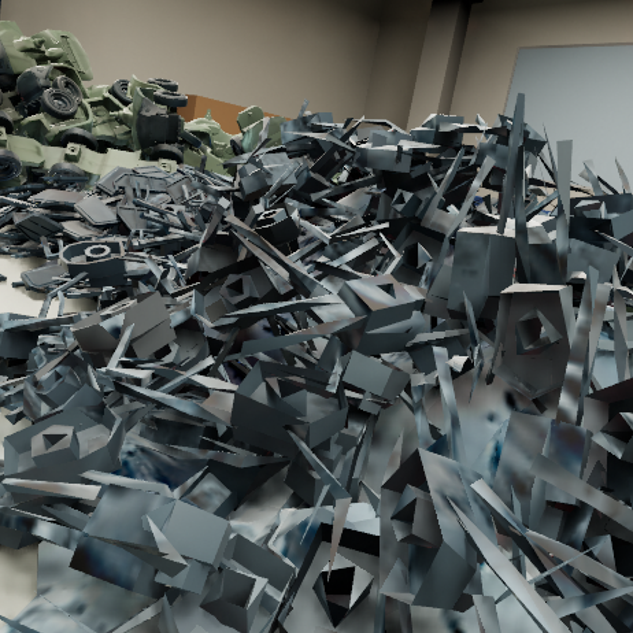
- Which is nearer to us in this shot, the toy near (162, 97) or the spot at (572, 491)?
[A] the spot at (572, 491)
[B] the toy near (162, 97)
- [A]
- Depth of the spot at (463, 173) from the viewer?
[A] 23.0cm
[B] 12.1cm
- [A]
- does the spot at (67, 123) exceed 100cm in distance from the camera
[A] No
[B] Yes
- [A]
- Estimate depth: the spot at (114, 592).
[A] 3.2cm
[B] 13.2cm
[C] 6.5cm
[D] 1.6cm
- [B]
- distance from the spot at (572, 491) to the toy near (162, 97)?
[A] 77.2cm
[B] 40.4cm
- [A]
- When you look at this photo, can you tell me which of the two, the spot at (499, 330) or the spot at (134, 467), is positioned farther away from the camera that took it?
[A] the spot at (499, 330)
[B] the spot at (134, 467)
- [B]
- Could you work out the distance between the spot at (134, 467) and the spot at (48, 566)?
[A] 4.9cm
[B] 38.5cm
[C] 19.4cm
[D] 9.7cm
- [A]
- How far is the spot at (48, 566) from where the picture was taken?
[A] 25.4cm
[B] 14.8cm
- [B]
